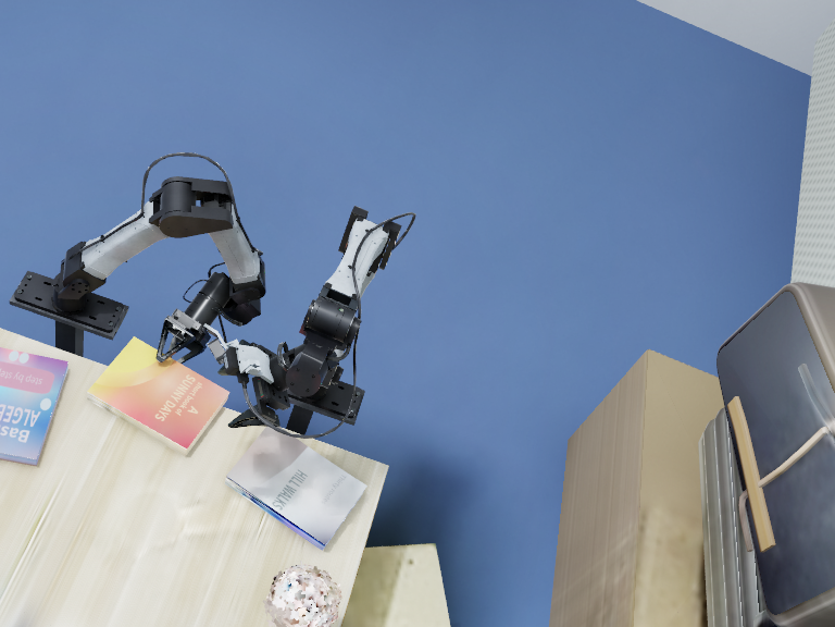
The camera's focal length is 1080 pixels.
width of the book at 162,386 - 0.5 feet
the book at 162,386 length - 0.7 feet
more distant of the potted pink flower / the book at 162,386 - the book
Euclidean distance the grey book at 270,475 to the book at 162,386 - 0.9 feet
